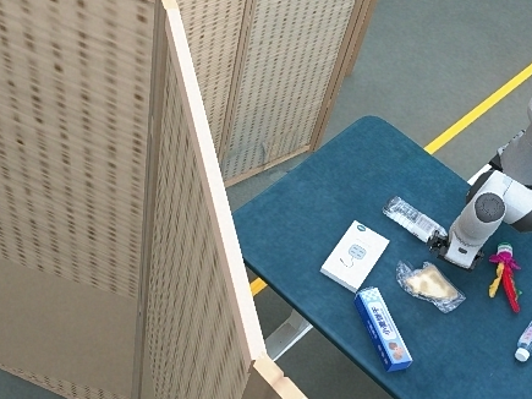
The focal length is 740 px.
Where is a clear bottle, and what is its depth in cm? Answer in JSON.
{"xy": [530, 337], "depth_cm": 191.8}
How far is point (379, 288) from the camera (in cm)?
198.7
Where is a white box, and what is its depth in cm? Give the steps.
Pixel: (352, 260)
Endpoints: (337, 244), (372, 267)
Size in pixels = √((372 − 337)² + (267 − 244)²) = 42 px
Actual size ≈ 11.2 cm
Depth = focal length × actual size / size in pixels = 740 × 11.2 / 42 = 197.3 cm
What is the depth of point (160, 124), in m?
1.123
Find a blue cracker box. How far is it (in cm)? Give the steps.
Pixel: (374, 315)
Endpoints: (363, 289), (400, 369)
Size in pixels = √((400 − 363)² + (369 − 289)²) = 88 px
Actual size ≈ 22.0 cm
Depth = focal length × actual size / size in pixels = 740 × 22.0 / 88 = 185.0 cm
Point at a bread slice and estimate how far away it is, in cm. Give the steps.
Pixel: (422, 288)
Endpoints: (402, 260), (452, 310)
Size in pixels = √((452 − 402)² + (310 − 260)²) = 71 px
Actual size ≈ 18.6 cm
Depth = focal length × actual size / size in pixels = 740 × 18.6 / 71 = 193.9 cm
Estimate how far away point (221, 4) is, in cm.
211.4
